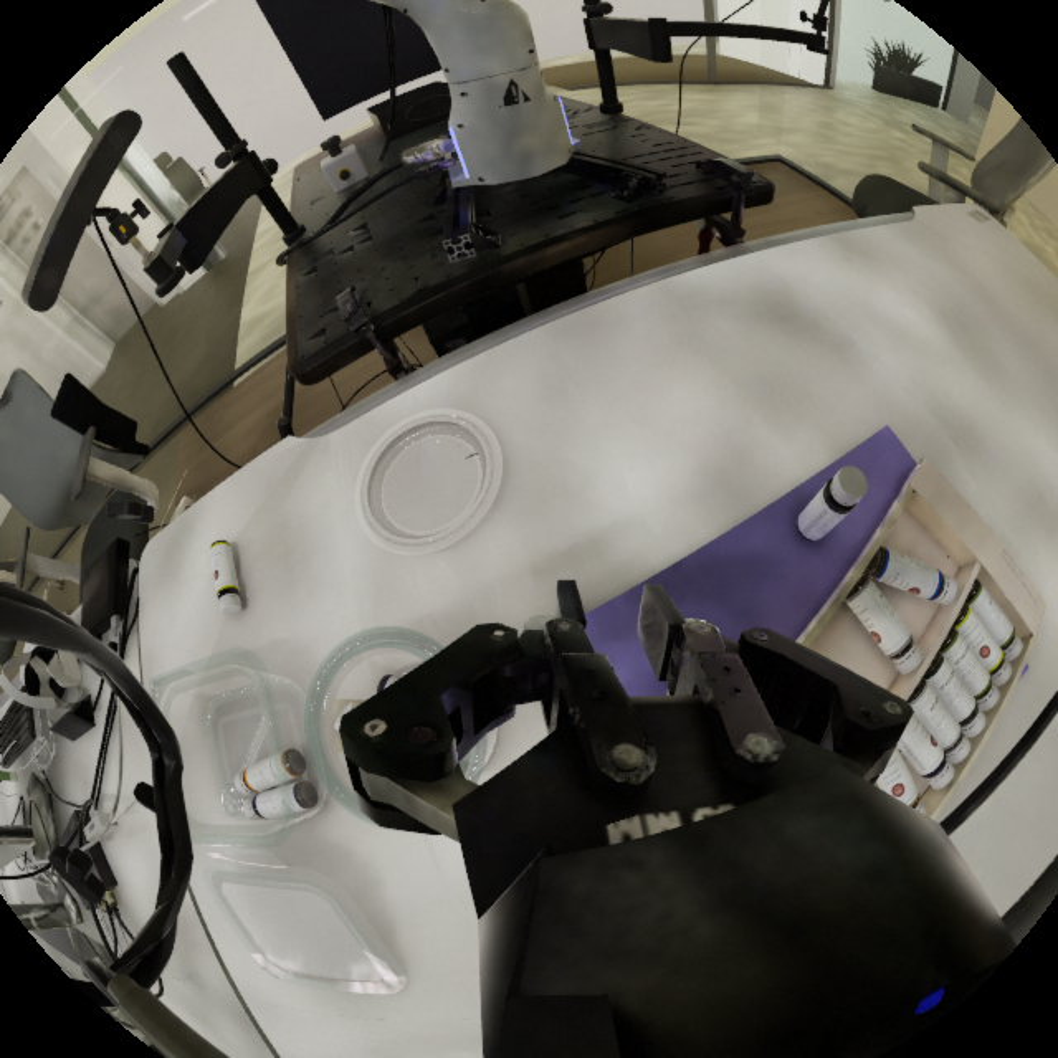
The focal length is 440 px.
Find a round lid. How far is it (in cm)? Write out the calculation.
Location: (450, 470)
Edges: (370, 538), (485, 423)
Apparent size = sqrt((485 - 370)**2 + (538 - 423)**2) = 163 px
True size ~ 13.4 cm
Distance from the camera = focal length * true size / apparent size = 440 * 13.4 / 163 = 36.2 cm
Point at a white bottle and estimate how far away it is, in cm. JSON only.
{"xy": [222, 574], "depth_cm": 36.1}
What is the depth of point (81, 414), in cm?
77.5
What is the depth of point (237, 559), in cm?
39.0
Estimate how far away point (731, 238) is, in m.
0.458
